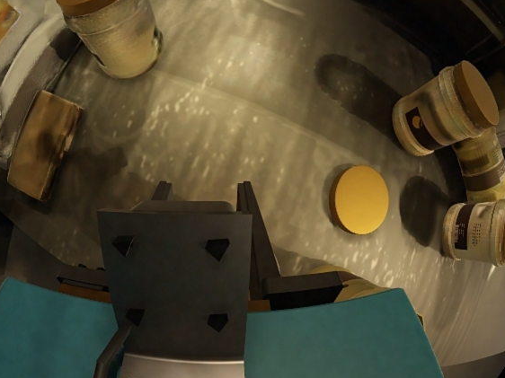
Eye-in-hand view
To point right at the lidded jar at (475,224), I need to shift 15.3 inches right and 3.4 inches down.
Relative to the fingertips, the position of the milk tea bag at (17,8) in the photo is higher.
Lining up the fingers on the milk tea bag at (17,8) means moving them 11.7 inches left and 7.7 inches up.
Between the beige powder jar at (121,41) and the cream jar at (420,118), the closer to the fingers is the beige powder jar.
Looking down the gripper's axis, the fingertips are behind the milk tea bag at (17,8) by 7.4 inches.
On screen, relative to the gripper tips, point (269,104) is higher.
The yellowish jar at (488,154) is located 17.6 inches from the end effector's fingertips.
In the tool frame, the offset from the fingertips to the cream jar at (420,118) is 10.9 inches right, 1.1 inches up and 4.9 inches forward.
